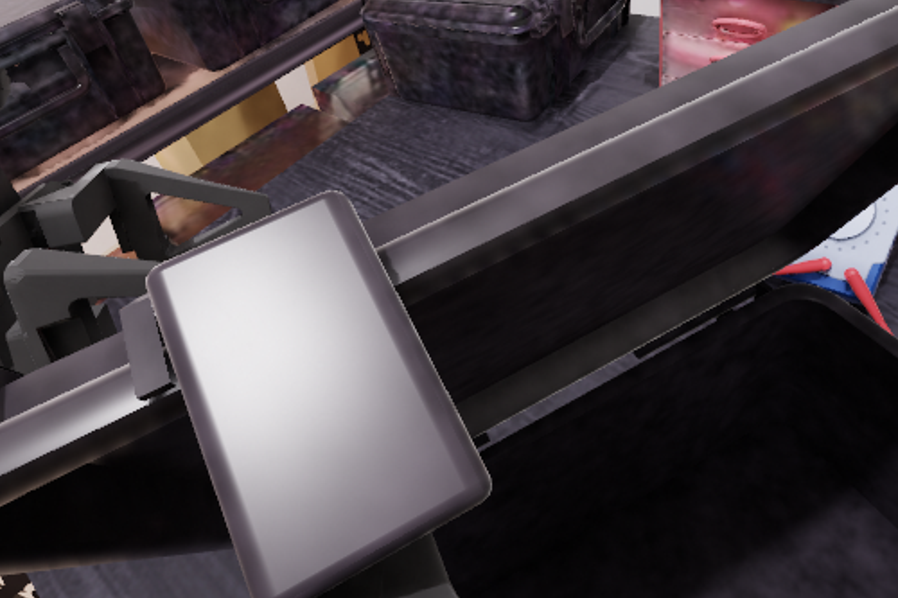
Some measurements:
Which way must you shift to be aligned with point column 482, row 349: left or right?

right

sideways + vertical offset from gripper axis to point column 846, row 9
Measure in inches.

3.1 in to the right / 3.0 in up

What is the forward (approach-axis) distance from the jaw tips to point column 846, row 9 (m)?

0.033 m

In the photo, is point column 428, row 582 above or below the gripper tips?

below

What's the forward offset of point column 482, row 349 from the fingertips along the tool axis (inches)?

3.7 in

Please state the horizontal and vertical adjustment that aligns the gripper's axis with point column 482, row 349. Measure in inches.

0.8 in to the right / 1.1 in down

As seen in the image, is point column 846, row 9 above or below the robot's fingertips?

above

